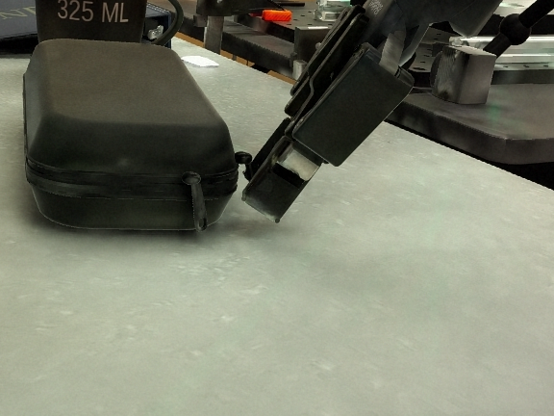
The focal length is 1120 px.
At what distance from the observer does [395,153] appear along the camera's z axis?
29.70 inches

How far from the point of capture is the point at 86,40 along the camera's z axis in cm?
72.7

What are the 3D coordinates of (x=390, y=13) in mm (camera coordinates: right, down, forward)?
(52, -89, 510)

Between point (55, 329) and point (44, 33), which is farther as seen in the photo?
point (44, 33)

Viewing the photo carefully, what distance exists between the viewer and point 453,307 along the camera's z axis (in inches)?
19.80

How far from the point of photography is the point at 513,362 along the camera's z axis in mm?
453

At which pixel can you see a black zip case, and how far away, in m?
(91,146), 0.532 m

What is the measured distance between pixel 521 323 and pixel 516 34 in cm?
45.4

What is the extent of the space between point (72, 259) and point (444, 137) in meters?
0.401

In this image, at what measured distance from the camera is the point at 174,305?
18.72 inches

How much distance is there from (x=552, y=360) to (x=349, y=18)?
0.654 feet

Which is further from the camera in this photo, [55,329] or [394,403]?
[55,329]

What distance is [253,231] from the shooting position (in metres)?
0.576

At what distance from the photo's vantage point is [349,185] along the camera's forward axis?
2.205 feet

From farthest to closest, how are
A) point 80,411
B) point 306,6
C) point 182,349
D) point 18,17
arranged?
point 306,6 > point 18,17 > point 182,349 > point 80,411

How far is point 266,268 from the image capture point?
528mm

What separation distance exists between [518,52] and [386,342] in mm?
631

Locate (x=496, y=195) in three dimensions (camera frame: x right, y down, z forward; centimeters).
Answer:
(13.4, -0.7, 68.0)
